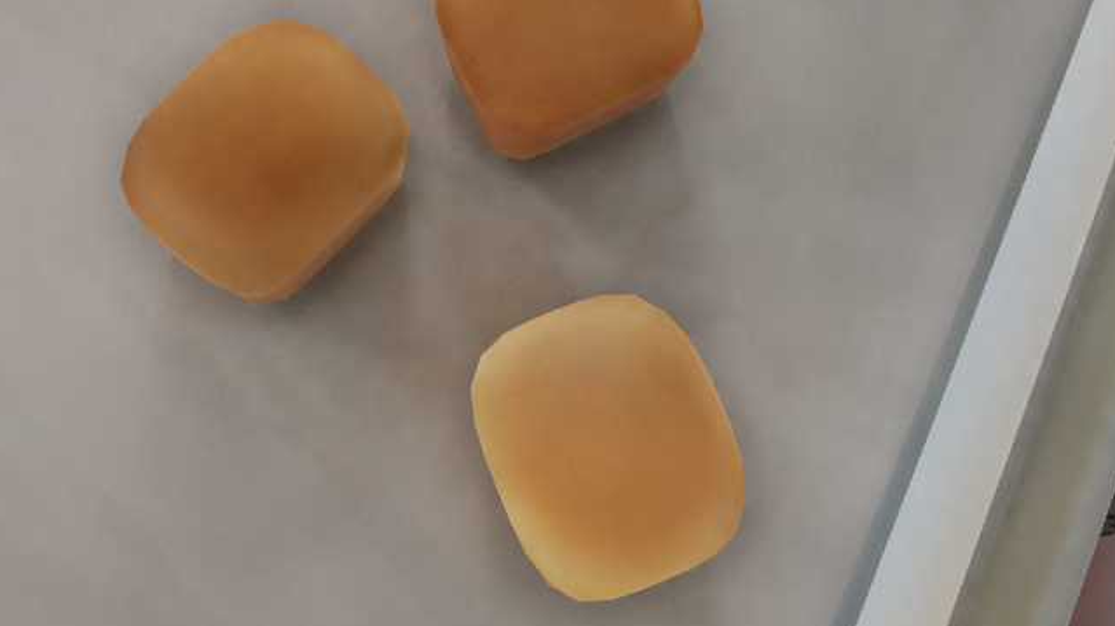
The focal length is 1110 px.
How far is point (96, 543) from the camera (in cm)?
24.7
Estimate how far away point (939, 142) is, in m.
0.288
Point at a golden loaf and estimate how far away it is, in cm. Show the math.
Position in the image: (269, 204)
Opposite edges: (171, 252), (362, 61)
Apparent size = sqrt((362 - 171)^2 + (252 - 61)^2) = 270 px
Actual size ≈ 5.5 cm
Depth = focal length * actual size / apparent size = 1110 * 5.5 / 270 = 22.6 cm
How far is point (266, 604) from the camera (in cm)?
24.6
